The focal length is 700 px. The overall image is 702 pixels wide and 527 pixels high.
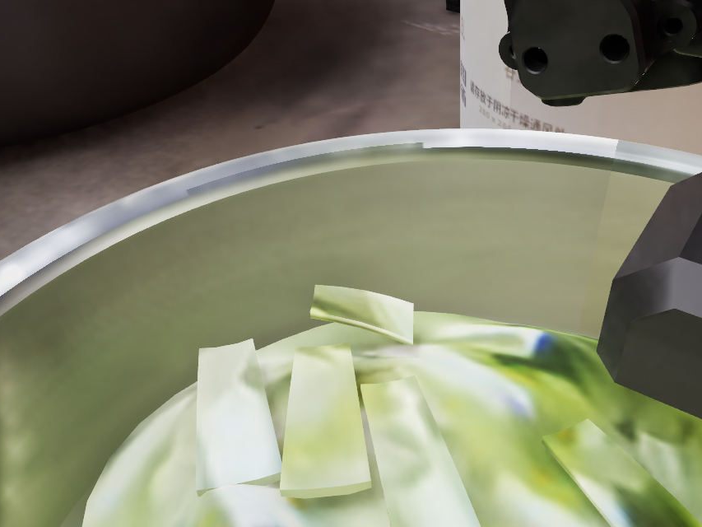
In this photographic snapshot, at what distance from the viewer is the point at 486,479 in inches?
8.28

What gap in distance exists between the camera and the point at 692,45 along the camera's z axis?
14.7cm

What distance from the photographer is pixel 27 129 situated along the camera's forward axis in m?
0.46

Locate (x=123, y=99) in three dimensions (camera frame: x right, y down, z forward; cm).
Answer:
(-15.7, -11.3, 48.7)

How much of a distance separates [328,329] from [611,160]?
13.0cm

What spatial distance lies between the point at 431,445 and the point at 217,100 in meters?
0.41

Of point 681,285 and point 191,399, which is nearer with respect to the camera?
point 681,285

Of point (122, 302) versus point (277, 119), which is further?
point (277, 119)

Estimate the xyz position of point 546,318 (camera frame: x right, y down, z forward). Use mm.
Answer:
(83, 23, 295)

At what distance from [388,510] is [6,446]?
117 millimetres

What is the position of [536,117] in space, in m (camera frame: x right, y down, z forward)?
(0.100, -0.079, 0.376)

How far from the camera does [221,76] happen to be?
0.58 m

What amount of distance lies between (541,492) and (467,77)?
11.35 inches

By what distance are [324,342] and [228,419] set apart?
2.68 inches

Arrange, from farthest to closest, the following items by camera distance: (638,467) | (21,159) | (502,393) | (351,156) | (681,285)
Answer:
(21,159)
(351,156)
(502,393)
(638,467)
(681,285)

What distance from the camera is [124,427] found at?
25.2 centimetres

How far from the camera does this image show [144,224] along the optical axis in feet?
0.82

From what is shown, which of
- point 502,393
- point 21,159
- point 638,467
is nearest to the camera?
point 638,467

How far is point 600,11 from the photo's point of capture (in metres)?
0.14

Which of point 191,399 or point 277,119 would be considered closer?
point 191,399

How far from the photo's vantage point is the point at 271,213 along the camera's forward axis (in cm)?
27.2

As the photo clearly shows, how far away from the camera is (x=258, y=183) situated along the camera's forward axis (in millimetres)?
268

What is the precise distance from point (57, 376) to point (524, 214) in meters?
0.18
